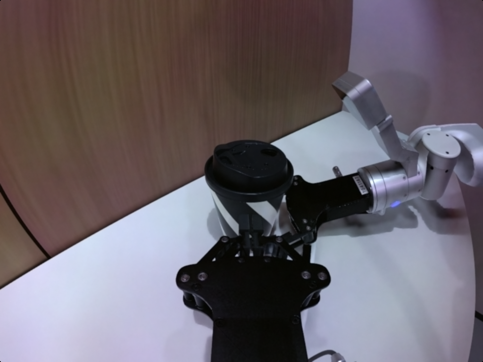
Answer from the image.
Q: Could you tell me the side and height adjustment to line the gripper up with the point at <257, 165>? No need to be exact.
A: 1 centimetre right and 3 centimetres up should do it.
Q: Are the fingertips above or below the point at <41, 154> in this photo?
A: The fingertips appear below the point at <41, 154> in the photo.
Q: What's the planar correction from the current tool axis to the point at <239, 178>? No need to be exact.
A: The alignment correction needed for the point at <239, 178> in the end effector's frame is 1 centimetre left and 3 centimetres up.
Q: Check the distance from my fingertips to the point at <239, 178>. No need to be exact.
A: Looks like 4 centimetres.
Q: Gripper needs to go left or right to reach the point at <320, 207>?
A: right
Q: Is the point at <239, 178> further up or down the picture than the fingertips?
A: The point at <239, 178> is further up in the picture.
